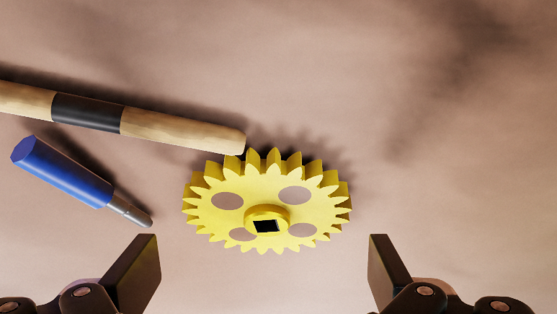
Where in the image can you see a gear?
(282, 216)

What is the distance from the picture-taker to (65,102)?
129 millimetres

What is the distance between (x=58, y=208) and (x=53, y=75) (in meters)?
0.090

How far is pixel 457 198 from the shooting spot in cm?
18.2

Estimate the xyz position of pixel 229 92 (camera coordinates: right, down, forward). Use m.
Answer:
(-0.017, -0.023, 0.134)

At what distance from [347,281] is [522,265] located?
0.363 ft

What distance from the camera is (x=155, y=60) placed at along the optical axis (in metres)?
0.125

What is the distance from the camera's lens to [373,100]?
5.37 inches

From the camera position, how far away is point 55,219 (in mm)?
200

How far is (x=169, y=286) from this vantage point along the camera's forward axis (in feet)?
0.880

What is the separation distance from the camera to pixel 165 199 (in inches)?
7.30

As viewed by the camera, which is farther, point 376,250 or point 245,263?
point 245,263

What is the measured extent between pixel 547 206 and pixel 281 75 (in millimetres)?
153

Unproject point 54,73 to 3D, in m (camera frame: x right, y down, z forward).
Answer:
(-0.075, -0.028, 0.129)

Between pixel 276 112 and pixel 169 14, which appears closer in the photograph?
pixel 169 14

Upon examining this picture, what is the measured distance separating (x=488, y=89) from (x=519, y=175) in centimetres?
5.9

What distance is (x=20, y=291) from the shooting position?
0.278 meters

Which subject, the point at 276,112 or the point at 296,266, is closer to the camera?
the point at 276,112

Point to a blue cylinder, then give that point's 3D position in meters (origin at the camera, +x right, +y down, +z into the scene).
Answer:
[34, 157], at (-0.090, 0.000, 0.141)
